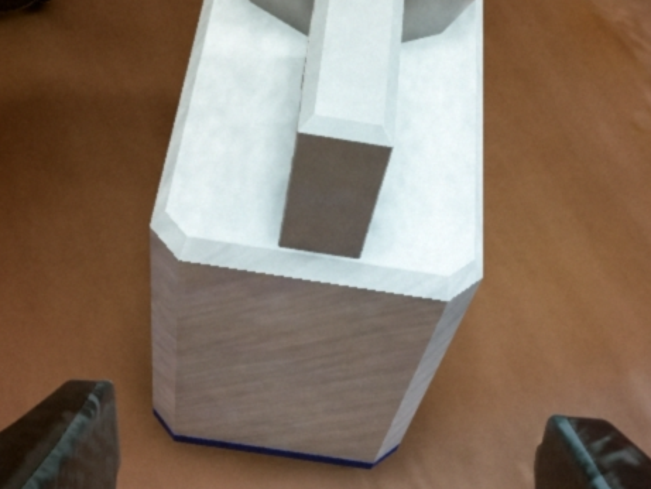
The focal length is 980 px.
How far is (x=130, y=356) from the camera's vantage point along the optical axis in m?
0.237

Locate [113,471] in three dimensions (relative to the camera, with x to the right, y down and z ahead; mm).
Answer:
(-21, 23, 99)

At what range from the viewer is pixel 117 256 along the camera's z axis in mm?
253

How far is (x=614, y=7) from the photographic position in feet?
1.103

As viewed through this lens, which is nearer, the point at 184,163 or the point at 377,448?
the point at 184,163

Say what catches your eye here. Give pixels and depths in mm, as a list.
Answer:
- canister (291, 358): 188 mm

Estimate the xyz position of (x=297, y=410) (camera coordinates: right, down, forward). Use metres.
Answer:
(-0.006, 0.035, 0.207)

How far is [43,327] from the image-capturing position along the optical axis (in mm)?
239

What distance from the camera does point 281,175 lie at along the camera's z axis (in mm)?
172

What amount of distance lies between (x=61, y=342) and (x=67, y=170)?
53 mm

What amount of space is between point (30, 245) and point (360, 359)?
0.352ft

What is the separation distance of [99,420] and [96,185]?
0.183 meters

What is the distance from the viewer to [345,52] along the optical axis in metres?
0.148

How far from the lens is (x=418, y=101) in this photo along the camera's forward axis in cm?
18.7

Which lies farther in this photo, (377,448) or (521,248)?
(521,248)

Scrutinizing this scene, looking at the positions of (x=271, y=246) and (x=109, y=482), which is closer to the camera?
(x=109, y=482)

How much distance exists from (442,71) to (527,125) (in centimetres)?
11.4

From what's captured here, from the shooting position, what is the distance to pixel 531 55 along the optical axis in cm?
31.7
